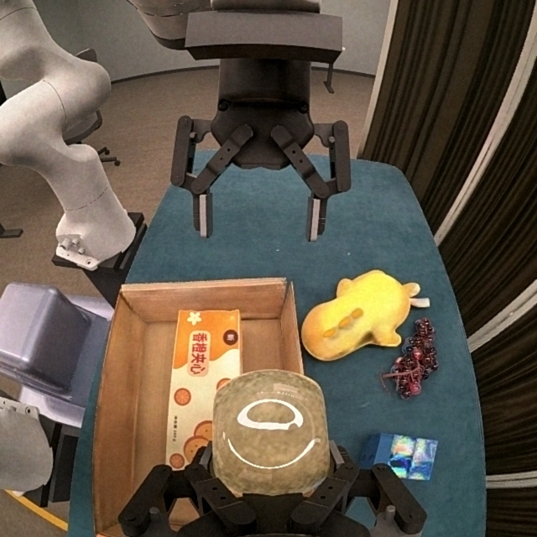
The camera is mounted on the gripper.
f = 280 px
The side offset from the fingertips to the yellow plush toy at <331, 339> works out to 8.6 cm to the right.
From the wrist cam's viewpoint, getting the tool on the yellow plush toy at <331, 339> means going up.
